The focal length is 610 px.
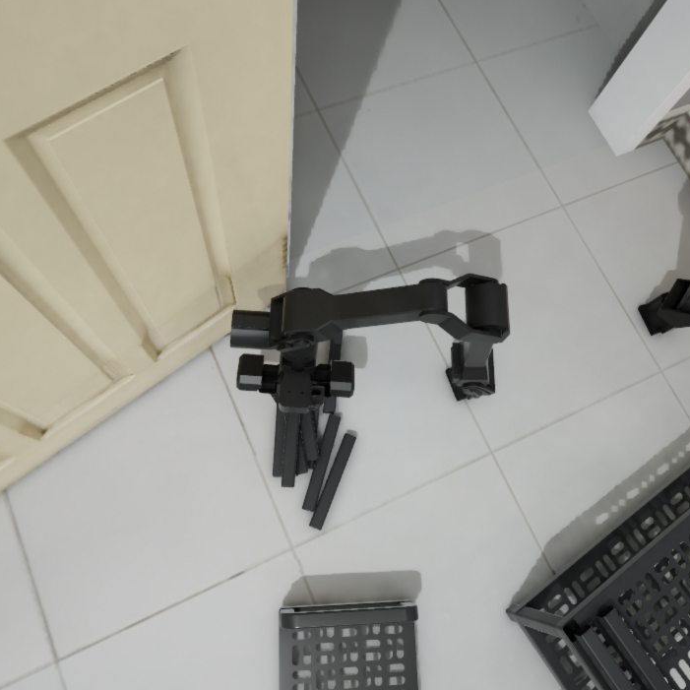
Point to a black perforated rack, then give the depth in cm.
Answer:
[357, 611], 93.5 cm

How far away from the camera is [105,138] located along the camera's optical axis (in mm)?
535

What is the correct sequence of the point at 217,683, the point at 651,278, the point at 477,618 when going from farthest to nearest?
1. the point at 651,278
2. the point at 477,618
3. the point at 217,683

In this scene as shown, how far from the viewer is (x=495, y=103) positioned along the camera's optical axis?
1384mm

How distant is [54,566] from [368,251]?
2.596 ft

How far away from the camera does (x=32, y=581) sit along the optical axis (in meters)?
1.001

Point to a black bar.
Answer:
[288,480]

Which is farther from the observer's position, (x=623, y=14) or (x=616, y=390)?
(x=623, y=14)

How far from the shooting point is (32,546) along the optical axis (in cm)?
101.6

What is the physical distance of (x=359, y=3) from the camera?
4.698ft

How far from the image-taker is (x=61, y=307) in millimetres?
709

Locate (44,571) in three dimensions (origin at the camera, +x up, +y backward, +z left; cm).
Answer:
(-36.7, -100.7, 48.7)

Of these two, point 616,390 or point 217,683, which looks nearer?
point 217,683

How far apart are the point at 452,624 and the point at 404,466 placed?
276mm

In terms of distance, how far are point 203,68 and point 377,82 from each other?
0.921m

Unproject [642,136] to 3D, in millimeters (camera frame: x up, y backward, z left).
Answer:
(456, -1326, -649)

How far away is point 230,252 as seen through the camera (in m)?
0.876

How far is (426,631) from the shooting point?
1035 mm

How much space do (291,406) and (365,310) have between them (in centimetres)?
20.9
